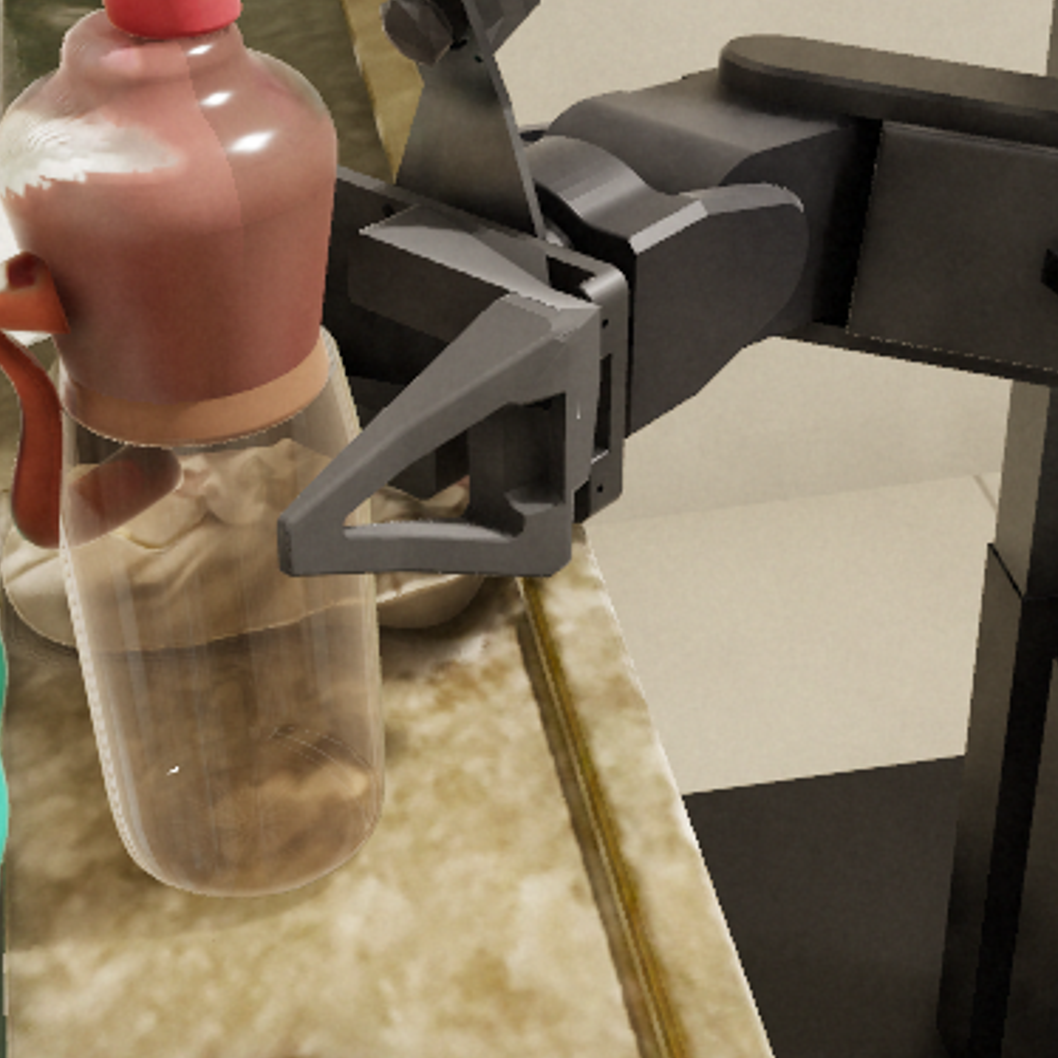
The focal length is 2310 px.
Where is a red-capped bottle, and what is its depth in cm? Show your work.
Location: (117, 230)
Edges: (17, 398), (344, 370)
Size in pixels = sqrt((344 - 17)^2 + (398 - 370)^2) = 328 px
Physical size ≈ 7.0 cm
Distance = focal length * physical size / size in pixels = 2310 * 7.0 / 328 = 49.3 cm
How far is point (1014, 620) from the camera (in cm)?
113.6
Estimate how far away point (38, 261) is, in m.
0.469
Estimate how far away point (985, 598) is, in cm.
117.5
